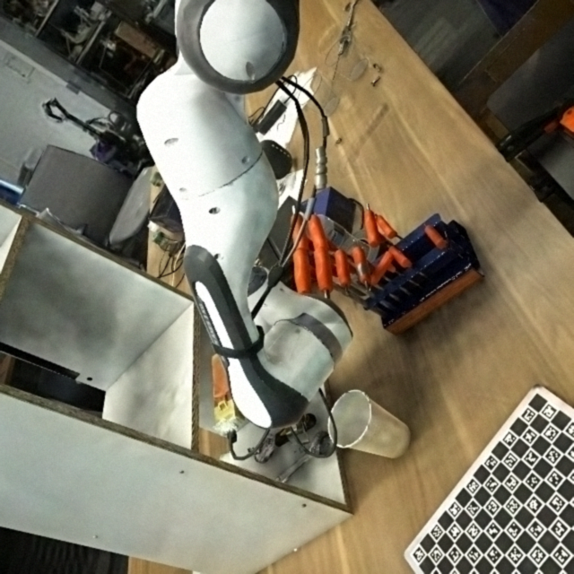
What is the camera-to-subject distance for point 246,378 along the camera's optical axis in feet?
2.253

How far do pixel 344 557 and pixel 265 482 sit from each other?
0.197 metres

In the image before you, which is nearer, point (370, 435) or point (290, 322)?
point (290, 322)

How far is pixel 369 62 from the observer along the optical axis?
160.7cm

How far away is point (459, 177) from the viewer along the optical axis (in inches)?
43.98

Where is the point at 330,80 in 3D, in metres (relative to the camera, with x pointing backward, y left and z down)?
(-1.752, -0.128, -0.607)

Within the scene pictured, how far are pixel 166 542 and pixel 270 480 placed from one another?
22.5 cm

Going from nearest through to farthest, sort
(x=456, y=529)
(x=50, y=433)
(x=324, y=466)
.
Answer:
1. (x=50, y=433)
2. (x=456, y=529)
3. (x=324, y=466)

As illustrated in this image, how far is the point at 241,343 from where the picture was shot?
0.657 meters

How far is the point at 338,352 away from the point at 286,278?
52.1 centimetres

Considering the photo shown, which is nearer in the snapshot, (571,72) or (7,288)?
(571,72)

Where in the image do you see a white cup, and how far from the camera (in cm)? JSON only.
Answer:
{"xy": [354, 426], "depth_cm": 95.1}

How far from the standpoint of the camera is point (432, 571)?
0.780 metres

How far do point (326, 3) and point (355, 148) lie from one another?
870 millimetres

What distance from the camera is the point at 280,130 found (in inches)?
73.54

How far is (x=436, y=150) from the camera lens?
1.209m

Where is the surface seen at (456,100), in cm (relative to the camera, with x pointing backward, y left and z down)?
(-123.1, -34.9, -38.4)

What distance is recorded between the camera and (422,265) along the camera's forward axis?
3.148 ft
